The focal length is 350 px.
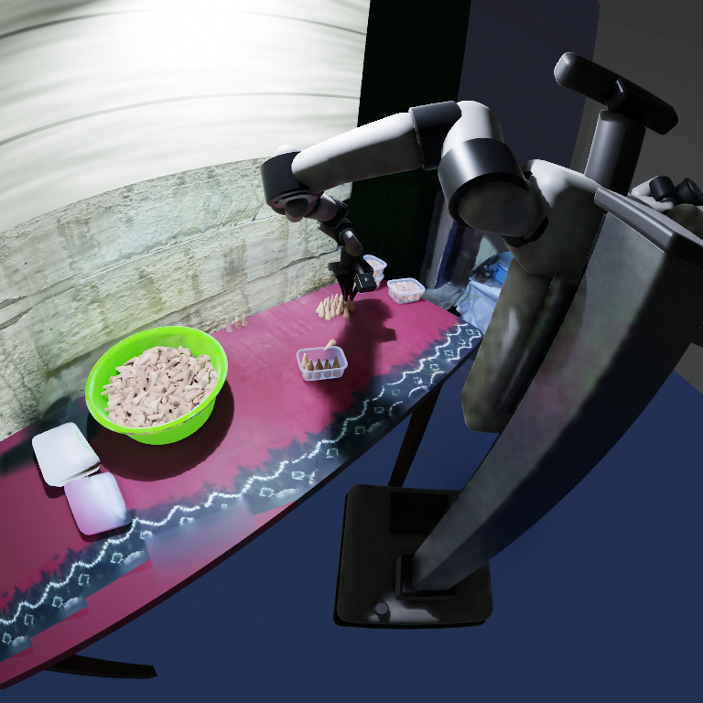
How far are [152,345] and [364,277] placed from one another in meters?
0.51

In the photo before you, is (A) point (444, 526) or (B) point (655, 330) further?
(A) point (444, 526)

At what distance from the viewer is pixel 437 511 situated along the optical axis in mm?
1048

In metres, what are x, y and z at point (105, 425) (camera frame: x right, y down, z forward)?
(-0.423, 0.127, 0.497)

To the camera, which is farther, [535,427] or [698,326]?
[535,427]

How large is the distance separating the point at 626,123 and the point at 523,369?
0.33 metres

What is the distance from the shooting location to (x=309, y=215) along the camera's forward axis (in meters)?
0.61

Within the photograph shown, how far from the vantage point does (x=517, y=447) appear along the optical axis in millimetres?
414

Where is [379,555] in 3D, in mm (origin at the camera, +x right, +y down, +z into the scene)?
(83, 607, 930)

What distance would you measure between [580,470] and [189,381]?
67.7 cm

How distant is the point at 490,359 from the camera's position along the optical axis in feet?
1.55

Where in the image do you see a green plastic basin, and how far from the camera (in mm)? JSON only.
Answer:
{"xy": [148, 338], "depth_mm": 702}

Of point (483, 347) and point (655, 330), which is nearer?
point (655, 330)

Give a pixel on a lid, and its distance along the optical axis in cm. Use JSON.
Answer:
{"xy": [96, 496], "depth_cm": 46.3}

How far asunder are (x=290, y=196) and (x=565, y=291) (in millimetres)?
373

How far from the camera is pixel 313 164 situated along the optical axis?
417 millimetres

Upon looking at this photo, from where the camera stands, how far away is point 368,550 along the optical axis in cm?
94.0

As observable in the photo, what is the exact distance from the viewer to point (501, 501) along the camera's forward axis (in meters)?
0.43

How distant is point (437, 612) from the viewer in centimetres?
79.2
